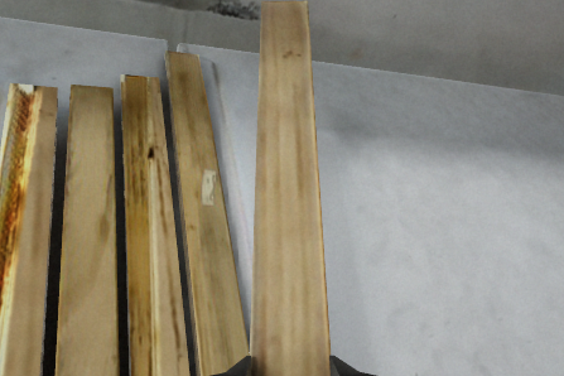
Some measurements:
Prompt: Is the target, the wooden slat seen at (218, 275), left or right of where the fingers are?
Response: Left.

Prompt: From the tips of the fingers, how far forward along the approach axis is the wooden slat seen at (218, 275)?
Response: 0.132 m.

